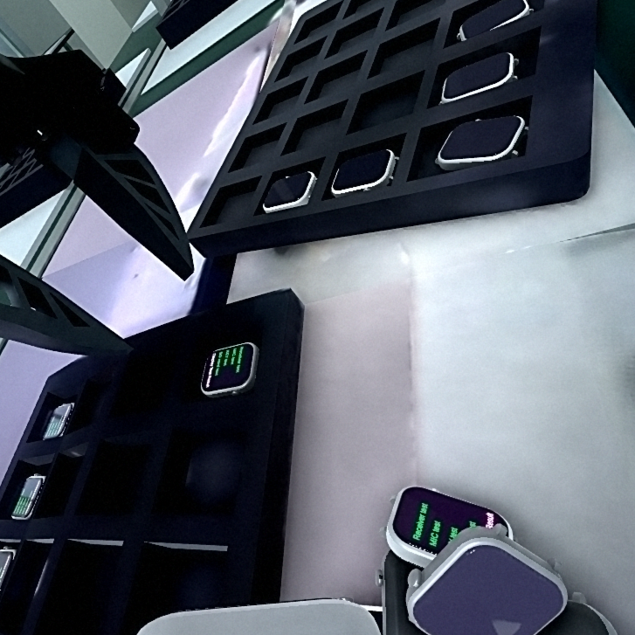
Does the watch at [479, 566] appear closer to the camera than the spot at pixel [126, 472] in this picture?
yes
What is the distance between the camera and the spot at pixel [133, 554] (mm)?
around 208 mm
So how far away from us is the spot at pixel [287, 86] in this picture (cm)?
around 46.9 cm
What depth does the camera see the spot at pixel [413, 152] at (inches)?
around 11.8 in
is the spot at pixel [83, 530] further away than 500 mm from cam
no
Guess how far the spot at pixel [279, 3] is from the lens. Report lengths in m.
around 0.824 m
